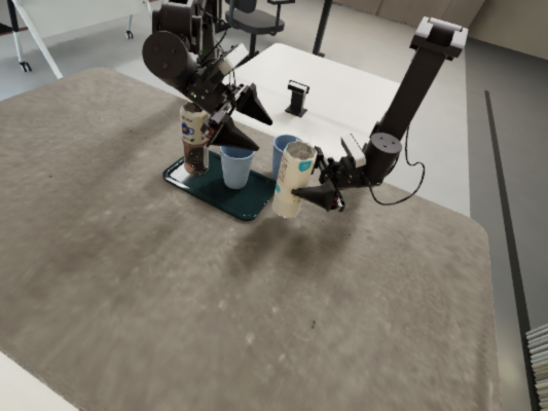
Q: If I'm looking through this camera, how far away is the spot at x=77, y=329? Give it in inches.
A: Roughly 18.1 in.
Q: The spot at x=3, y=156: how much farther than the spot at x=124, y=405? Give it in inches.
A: 10.8 in, approximately.
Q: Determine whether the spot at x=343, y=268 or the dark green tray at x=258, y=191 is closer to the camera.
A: The spot at x=343, y=268 is in front.
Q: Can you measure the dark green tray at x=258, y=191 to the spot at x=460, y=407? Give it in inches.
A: roughly 22.2 in
